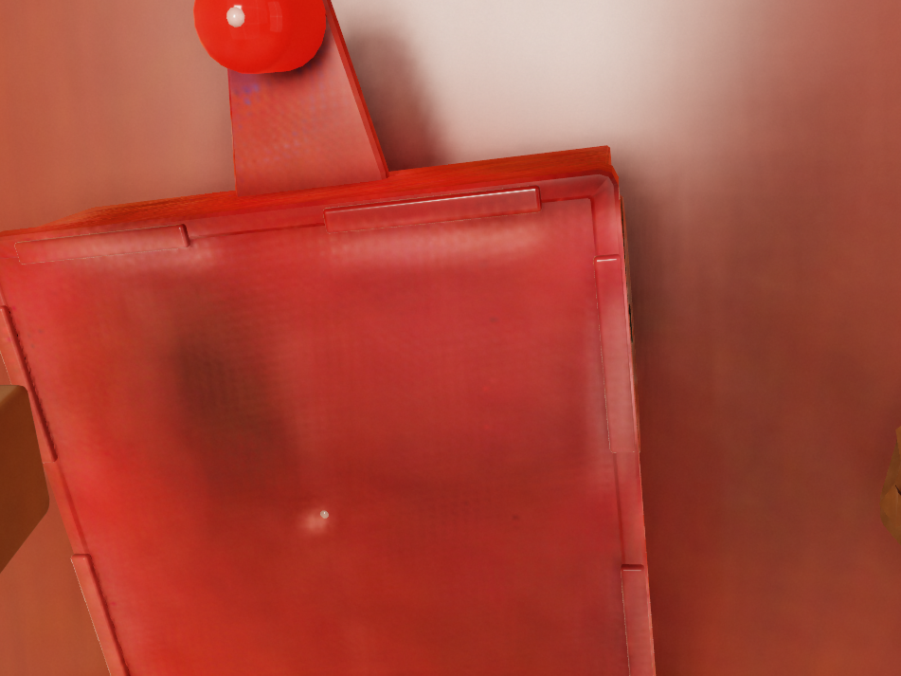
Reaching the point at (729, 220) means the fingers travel 4.1 centimeters to the right, 0.5 centimeters up and 5.5 centimeters forward.
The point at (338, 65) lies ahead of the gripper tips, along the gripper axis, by 3.8 centimeters.
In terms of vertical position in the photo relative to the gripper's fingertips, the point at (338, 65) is further up.
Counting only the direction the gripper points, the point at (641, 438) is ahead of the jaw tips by 5.6 centimeters.
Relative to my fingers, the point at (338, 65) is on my left.
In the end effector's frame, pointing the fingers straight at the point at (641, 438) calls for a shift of 3.2 centimeters to the right and 3.2 centimeters down.
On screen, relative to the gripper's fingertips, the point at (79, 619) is lower.
